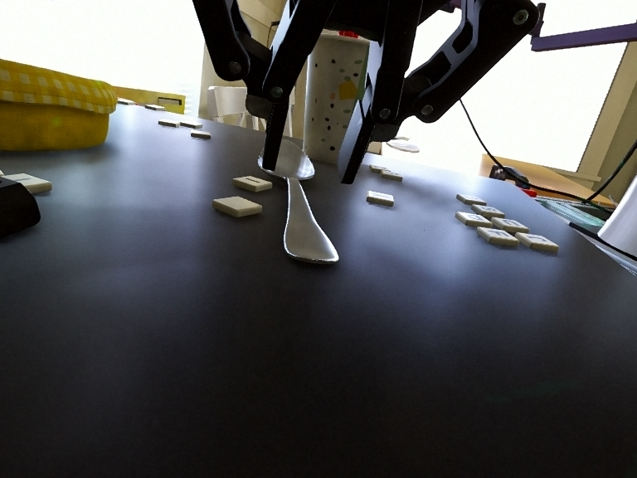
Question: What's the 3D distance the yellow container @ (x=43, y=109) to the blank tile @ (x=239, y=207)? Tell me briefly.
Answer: roughly 144 millimetres

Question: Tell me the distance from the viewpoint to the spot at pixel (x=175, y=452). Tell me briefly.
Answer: Roughly 82 millimetres from the viewpoint.

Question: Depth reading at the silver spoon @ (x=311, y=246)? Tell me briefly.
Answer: Estimated at 191 millimetres.

